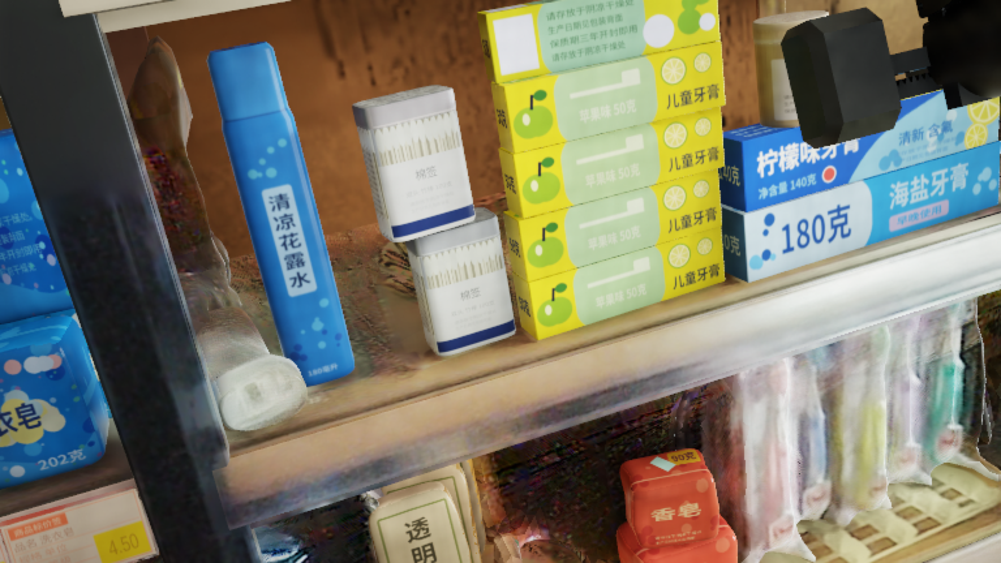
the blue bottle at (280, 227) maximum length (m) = 0.211
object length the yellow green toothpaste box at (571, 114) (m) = 0.148
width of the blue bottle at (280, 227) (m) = 0.042
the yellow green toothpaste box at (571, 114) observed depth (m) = 0.537
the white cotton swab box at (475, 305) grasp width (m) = 0.060
